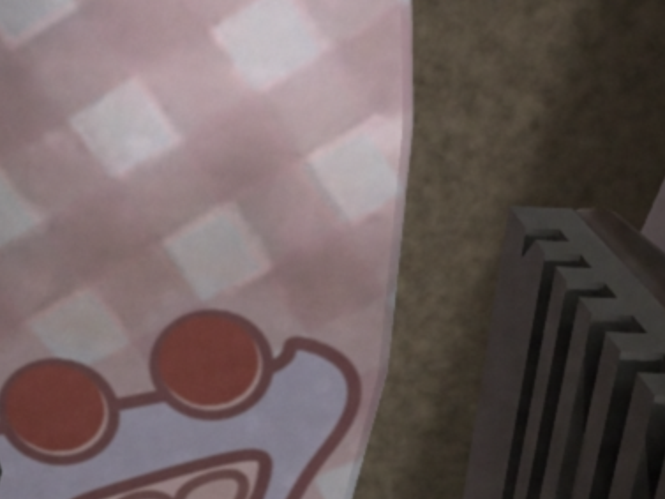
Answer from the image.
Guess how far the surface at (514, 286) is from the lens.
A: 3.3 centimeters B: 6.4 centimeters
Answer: B
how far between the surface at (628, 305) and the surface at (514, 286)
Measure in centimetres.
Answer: 1.2 centimeters
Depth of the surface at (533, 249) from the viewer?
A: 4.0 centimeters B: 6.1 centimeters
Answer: B
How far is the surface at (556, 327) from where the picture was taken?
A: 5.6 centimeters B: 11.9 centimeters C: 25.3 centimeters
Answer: A
